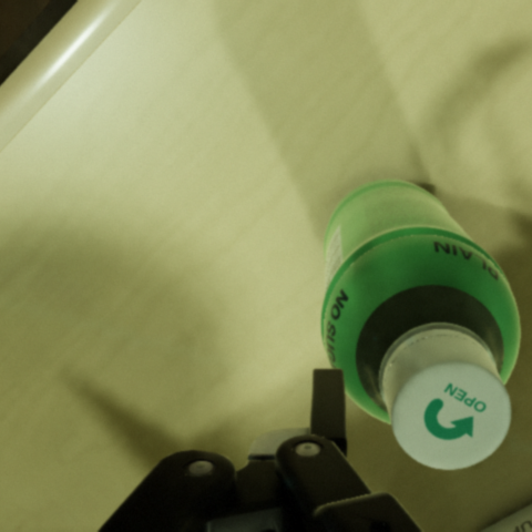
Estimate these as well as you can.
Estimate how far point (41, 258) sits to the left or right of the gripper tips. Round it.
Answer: 19 cm left.
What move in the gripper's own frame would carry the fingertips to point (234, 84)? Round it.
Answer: 8 cm left, 8 cm up and 20 cm forward.
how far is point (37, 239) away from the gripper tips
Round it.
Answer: Approx. 28 cm.
